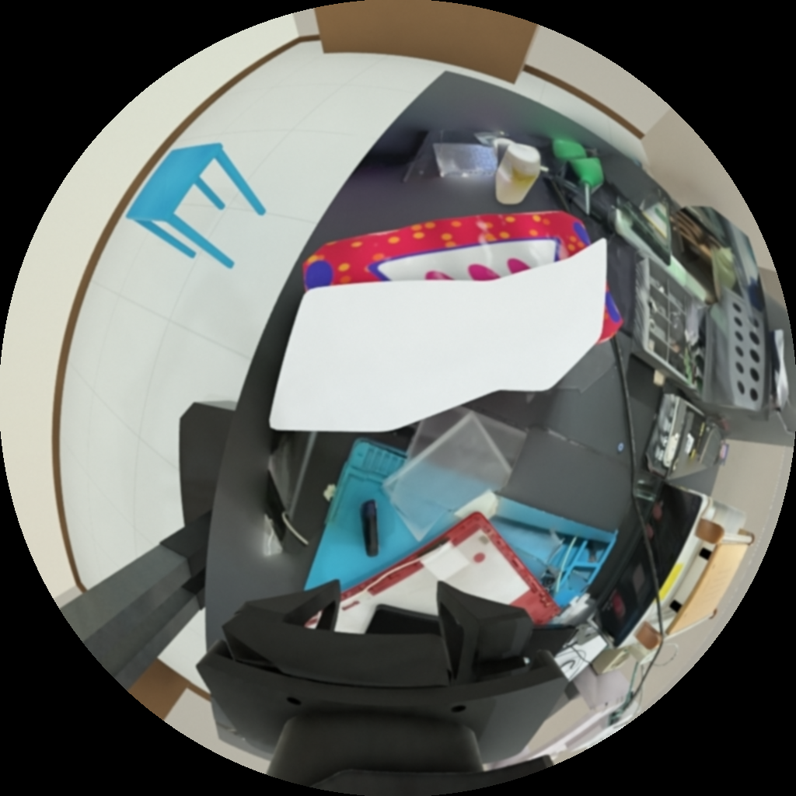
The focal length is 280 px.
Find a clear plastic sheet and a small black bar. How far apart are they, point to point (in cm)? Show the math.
Clear plastic sheet: at (439, 463), depth ≈ 20.6 cm
Small black bar: at (367, 516), depth ≈ 20.0 cm
Difference across the image ≈ 7.0 cm
Depth difference = 20.6 − 20.0 = 0.6 cm
Straight-line distance = √(difference across the image² + depth difference²) = √(7.0² + 0.6²) = 7.0 cm
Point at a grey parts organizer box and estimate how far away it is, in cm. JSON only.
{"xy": [662, 350], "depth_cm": 18.4}
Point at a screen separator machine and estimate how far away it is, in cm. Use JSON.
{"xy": [675, 515], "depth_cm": 16.6}
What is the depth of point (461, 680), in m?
0.066
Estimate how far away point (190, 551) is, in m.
0.348
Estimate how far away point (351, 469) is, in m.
0.206
